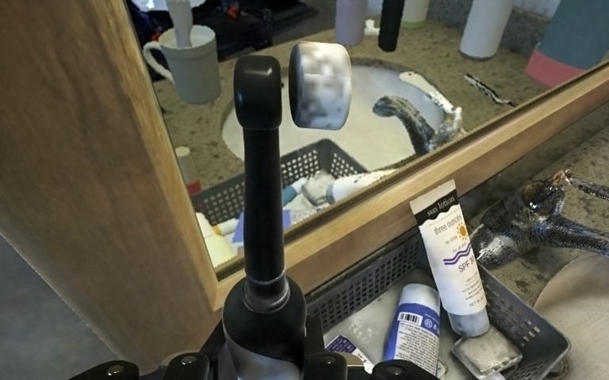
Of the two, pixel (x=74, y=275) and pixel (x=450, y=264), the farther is pixel (x=450, y=264).
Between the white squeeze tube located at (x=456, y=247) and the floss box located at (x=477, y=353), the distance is 9.9 cm.
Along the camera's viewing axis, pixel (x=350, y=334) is 37.1 cm out.
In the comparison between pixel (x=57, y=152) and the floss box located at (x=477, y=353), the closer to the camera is pixel (x=57, y=152).
